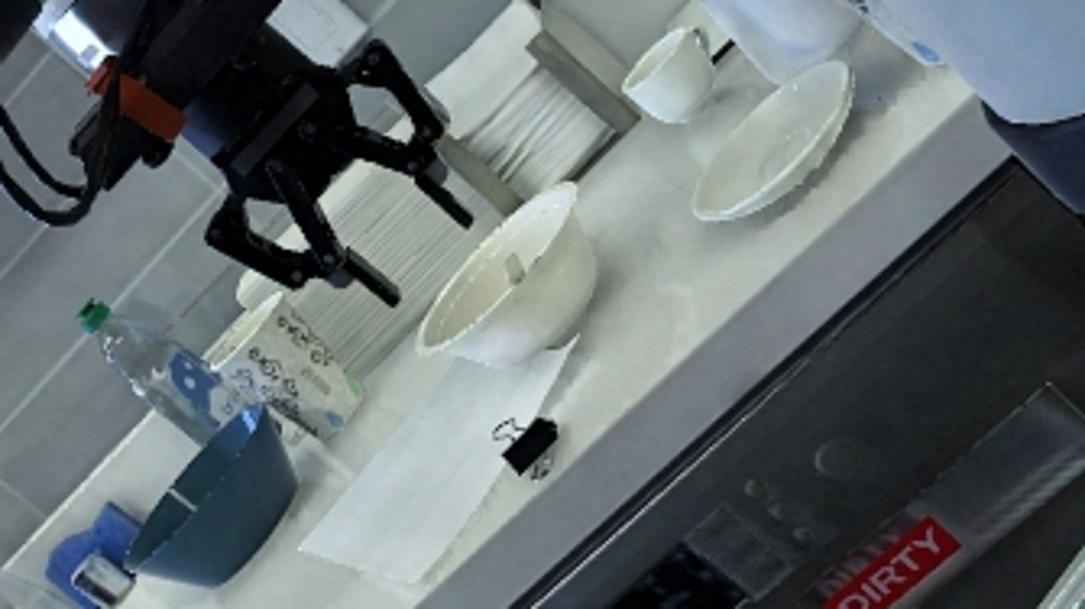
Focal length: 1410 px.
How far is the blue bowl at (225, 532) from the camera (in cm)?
110.8
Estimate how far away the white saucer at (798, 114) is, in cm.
77.0
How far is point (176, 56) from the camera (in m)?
0.630
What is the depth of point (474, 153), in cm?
116.8
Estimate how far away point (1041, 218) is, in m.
0.697
